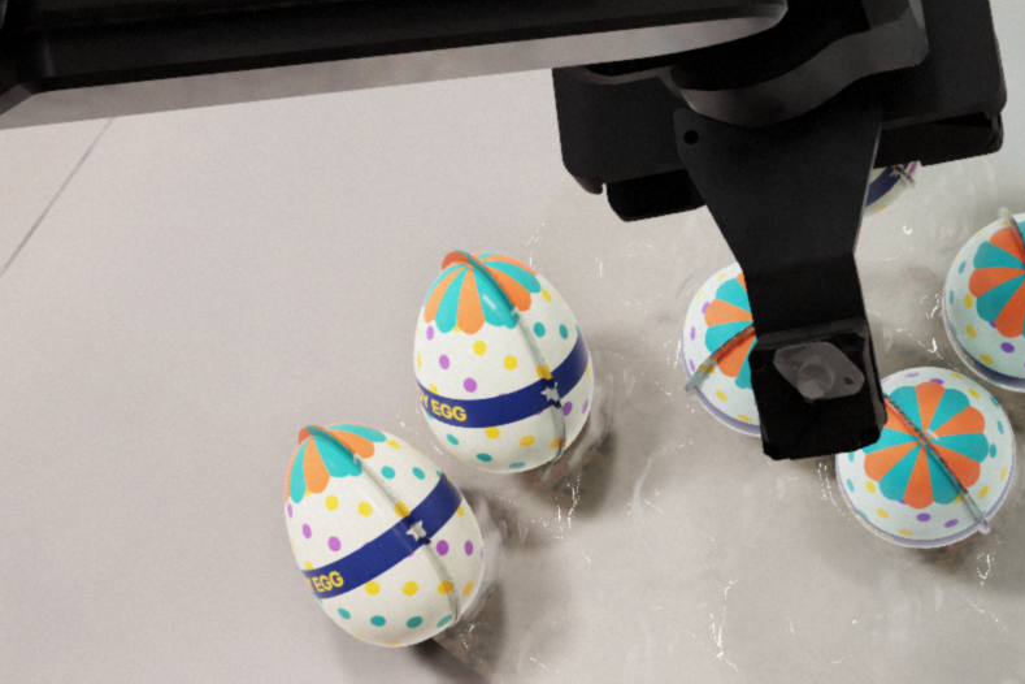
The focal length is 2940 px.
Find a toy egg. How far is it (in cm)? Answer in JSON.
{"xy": [507, 359], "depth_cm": 79.9}
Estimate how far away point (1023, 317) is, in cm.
77.1
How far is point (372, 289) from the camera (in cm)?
88.1
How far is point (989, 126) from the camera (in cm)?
67.3
